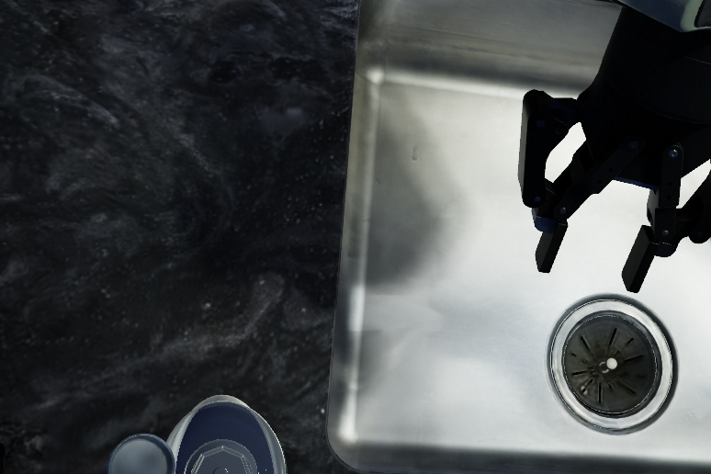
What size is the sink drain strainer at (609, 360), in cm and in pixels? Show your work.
True size ≈ 8.8 cm
Endpoints: (609, 315), (609, 413)
Size in the image = 413 − 315 = 98 px
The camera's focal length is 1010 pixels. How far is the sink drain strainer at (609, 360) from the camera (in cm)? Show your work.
Depth = focal length × true size ÷ size in the image = 1010 × 8.8 ÷ 98 = 90.7 cm
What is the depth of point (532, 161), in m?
0.551
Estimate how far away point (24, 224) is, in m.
0.674
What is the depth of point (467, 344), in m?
0.873
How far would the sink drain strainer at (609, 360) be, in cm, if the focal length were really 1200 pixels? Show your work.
Depth = focal length × true size ÷ size in the image = 1200 × 8.8 ÷ 98 = 107.8 cm
